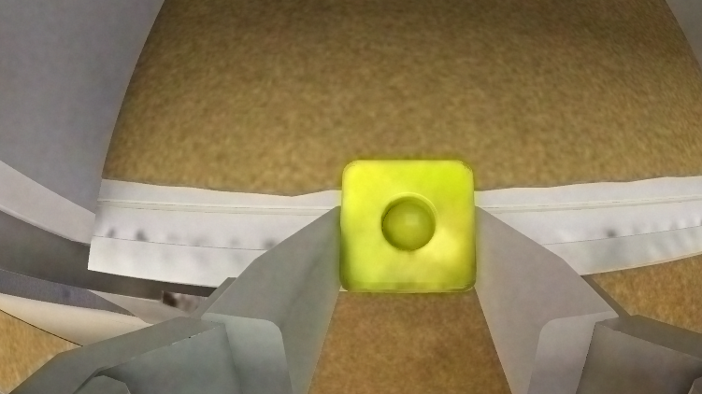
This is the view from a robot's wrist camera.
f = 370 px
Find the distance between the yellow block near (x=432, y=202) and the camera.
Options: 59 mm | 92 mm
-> 92 mm
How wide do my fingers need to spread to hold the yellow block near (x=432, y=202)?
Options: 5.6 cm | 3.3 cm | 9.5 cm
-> 3.3 cm
